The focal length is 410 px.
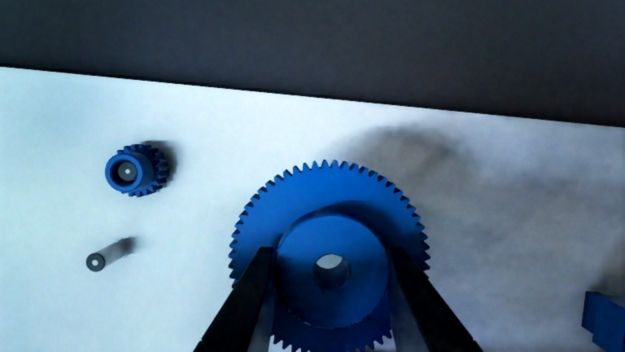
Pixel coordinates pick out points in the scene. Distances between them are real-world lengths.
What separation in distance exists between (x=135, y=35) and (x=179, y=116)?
4.3cm

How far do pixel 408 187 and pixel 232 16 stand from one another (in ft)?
0.36

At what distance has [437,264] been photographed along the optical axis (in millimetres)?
184

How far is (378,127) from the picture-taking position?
17.9cm

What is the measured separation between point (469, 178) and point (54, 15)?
0.650 ft

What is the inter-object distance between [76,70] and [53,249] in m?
0.08

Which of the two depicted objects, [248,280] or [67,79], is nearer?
[248,280]

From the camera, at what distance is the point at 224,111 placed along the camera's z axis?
17.8 centimetres

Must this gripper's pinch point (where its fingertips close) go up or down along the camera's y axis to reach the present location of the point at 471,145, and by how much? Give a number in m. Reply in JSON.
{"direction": "up", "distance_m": 0.038}

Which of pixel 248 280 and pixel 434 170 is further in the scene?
pixel 434 170

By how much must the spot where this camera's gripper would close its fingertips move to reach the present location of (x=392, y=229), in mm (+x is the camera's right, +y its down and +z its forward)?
(21, -8, 4)

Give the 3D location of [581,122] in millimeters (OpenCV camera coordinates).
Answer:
(122, -24, 186)

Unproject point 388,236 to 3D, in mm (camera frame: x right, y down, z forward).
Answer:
(23, 19, 126)

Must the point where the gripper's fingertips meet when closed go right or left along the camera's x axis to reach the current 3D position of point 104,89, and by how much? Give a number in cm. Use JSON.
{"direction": "left", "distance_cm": 9.4}

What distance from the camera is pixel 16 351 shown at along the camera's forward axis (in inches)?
7.35

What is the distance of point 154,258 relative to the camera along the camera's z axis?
0.18 metres

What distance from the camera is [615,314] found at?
16.4 centimetres

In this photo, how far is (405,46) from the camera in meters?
0.18

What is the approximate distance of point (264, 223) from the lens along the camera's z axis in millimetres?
125

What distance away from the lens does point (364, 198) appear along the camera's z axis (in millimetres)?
125

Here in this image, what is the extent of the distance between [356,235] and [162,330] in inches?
4.74

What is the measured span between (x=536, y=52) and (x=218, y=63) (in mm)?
143

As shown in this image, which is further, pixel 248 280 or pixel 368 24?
pixel 368 24

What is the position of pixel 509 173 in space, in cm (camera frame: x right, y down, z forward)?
(8.7, -0.1, 18.0)

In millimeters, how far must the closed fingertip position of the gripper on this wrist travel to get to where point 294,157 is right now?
68
